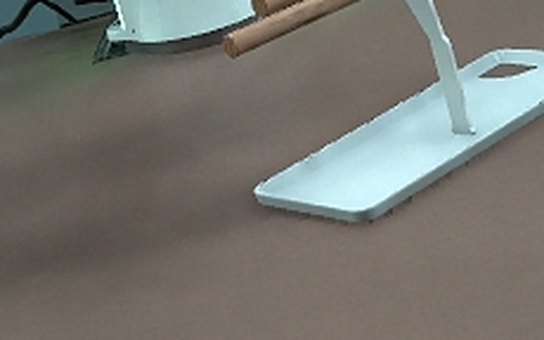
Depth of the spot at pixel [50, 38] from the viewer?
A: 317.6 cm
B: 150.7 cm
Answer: B
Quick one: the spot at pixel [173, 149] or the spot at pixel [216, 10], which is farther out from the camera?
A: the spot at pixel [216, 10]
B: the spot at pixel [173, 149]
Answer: A
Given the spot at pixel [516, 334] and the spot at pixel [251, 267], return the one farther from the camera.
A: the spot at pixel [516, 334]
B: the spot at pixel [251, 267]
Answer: B
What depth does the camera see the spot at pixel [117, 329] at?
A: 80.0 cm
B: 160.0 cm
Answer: A
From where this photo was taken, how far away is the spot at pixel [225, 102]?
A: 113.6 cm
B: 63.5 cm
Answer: A
